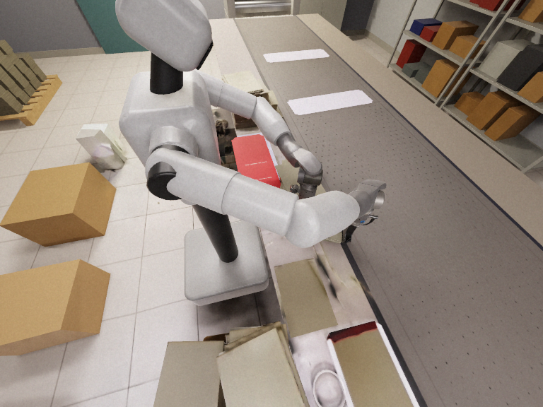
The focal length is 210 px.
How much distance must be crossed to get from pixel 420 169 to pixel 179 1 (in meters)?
1.186

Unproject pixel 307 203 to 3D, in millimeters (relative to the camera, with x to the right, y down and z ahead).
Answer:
(63, -1, 361)

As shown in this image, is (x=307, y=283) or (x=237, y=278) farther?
(x=237, y=278)

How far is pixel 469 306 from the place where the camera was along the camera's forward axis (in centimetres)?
70.7

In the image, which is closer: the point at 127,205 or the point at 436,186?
the point at 436,186

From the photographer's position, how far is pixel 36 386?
3.875ft

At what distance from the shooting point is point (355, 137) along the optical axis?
122.1cm

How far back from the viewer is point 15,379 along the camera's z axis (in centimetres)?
119.5

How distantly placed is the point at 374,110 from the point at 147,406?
221.9cm

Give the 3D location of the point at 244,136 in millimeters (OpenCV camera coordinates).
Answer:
(-159, -395, 1218)

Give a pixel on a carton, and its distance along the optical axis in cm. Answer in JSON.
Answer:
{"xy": [77, 297], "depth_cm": 121.9}

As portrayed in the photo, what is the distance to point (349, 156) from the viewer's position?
1.126 metres

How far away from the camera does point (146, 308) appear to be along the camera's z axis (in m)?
1.416

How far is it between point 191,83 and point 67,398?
1781 mm

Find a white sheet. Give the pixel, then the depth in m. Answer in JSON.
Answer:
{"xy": [325, 99], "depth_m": 1.452}

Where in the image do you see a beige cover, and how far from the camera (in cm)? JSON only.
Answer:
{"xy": [378, 384], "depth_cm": 58.4}

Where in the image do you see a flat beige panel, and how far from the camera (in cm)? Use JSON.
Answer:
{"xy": [293, 284], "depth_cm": 74.0}

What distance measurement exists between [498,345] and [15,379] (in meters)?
2.319

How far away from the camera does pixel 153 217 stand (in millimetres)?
1825

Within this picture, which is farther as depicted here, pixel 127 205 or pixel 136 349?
pixel 127 205

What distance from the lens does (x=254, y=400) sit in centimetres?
46.1
